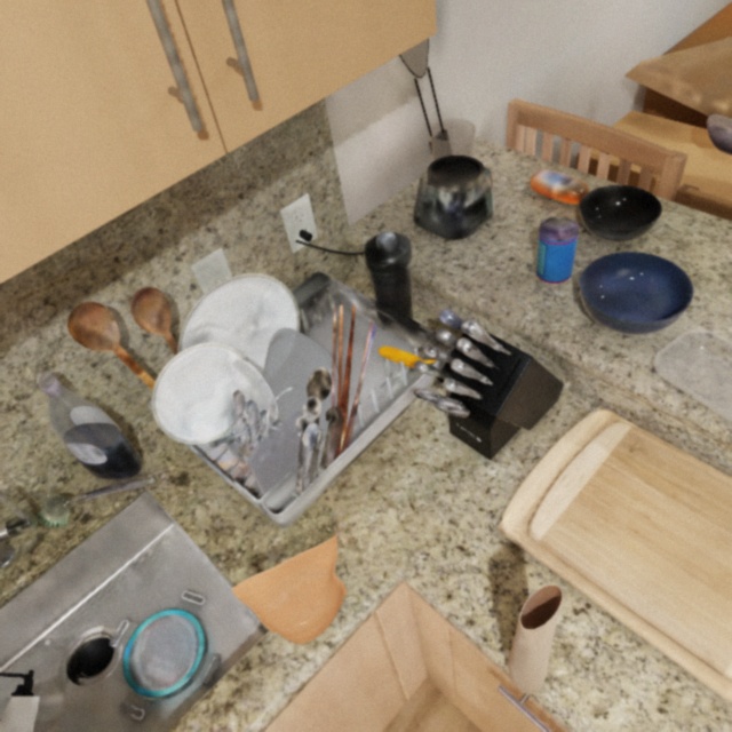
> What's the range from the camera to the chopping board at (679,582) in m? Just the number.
0.886
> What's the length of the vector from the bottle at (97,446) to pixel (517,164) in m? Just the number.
1.144
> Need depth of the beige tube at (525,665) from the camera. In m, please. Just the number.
0.746
